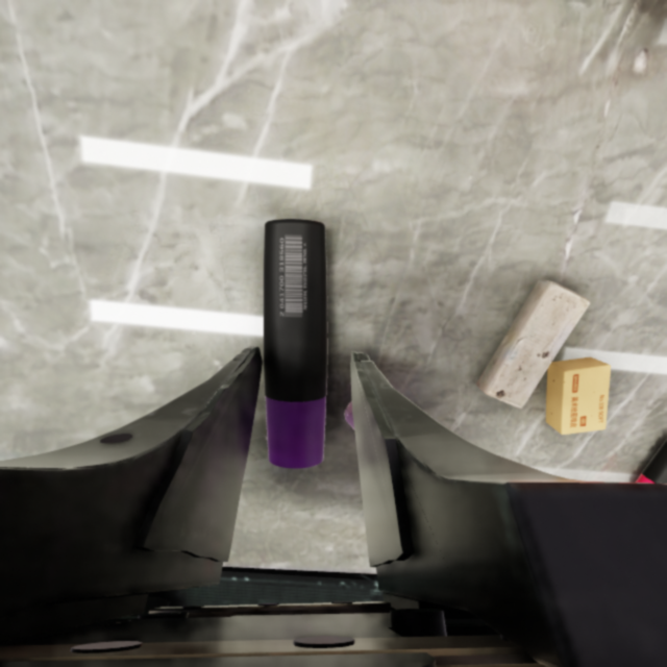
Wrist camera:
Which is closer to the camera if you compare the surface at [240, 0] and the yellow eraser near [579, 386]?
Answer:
surface at [240, 0]
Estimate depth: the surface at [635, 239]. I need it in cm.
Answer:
15.5
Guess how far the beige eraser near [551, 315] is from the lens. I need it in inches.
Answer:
5.9
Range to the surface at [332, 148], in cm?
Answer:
14.1
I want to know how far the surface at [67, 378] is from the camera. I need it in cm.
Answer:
16.2
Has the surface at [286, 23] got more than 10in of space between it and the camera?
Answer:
no
